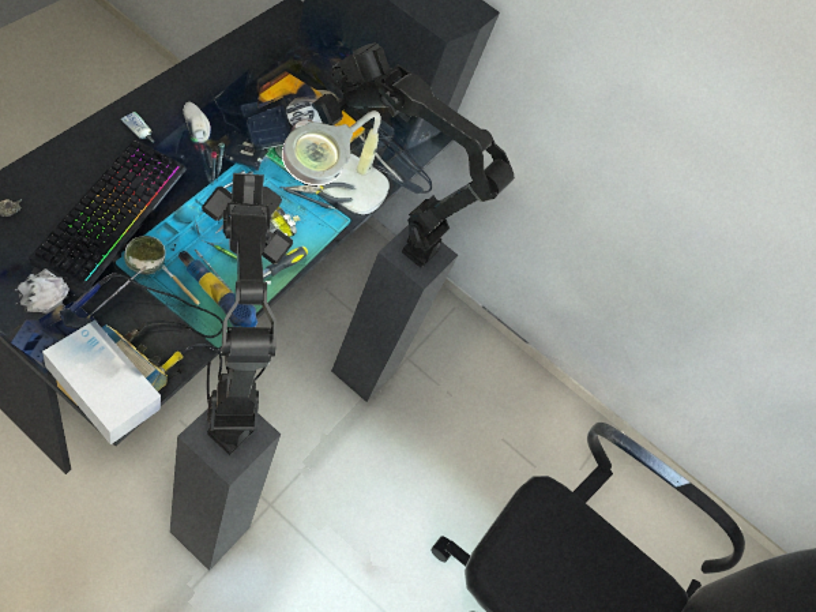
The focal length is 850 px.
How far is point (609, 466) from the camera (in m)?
2.106
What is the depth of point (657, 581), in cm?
193.7
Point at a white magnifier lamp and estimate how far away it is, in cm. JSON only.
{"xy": [326, 149], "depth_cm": 173.5}
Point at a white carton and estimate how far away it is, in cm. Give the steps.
Pixel: (115, 415)
Edges: (66, 336), (138, 424)
Apparent size = sqrt((138 - 66)**2 + (424 - 336)**2) = 114 px
Physical size ~ 20.1 cm
Distance from the camera = focal length * physical size / apparent size = 850 * 20.1 / 114 = 149.9 cm
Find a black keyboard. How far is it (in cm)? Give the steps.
Pixel: (83, 262)
Edges: (84, 196), (131, 234)
Apparent size = sqrt((131 - 84)**2 + (234 - 196)**2) = 60 px
Physical size ~ 13.1 cm
Distance from the camera = focal length * physical size / apparent size = 850 * 13.1 / 60 = 185.6 cm
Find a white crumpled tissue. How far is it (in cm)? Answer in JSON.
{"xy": [40, 299], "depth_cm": 168.6}
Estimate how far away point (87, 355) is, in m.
1.490
